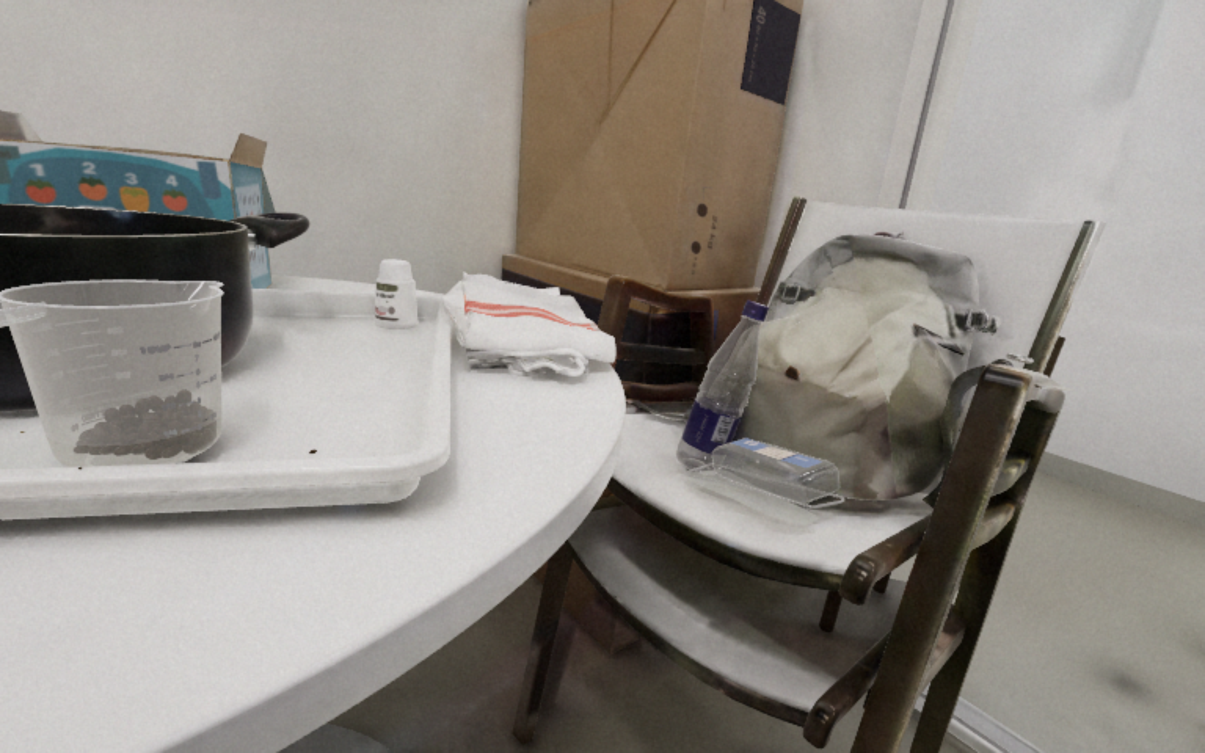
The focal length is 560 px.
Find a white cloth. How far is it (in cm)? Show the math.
Location: (575, 369)
Opposite edges: (469, 362), (586, 362)
Apparent span = 586 - 469 = 117 px
True span: about 10.3 cm
Distance = focal length * true span / apparent span = 560 * 10.3 / 117 = 49.3 cm
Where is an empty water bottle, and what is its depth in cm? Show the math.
Location: (722, 397)
Opposite edges: (703, 378), (748, 395)
Apparent span = sqrt((748 - 703)^2 + (395 - 378)^2) = 48 px
True span: about 6.1 cm
Distance = focal length * true span / apparent span = 560 * 6.1 / 48 = 71.2 cm
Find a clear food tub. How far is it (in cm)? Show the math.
Location: (741, 479)
Opposite edges: (712, 463), (844, 501)
Apparent span = sqrt((844 - 712)^2 + (501 - 463)^2) = 137 px
True span: about 15.3 cm
Distance = focal length * true span / apparent span = 560 * 15.3 / 137 = 62.5 cm
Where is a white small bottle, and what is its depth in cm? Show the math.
Location: (388, 316)
Opposite edges: (396, 260), (396, 329)
Apparent span = 329 - 260 = 69 px
True span: about 7.2 cm
Distance = focal length * true span / apparent span = 560 * 7.2 / 69 = 58.4 cm
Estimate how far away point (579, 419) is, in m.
0.415
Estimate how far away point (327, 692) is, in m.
0.189
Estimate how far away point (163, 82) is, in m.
0.919
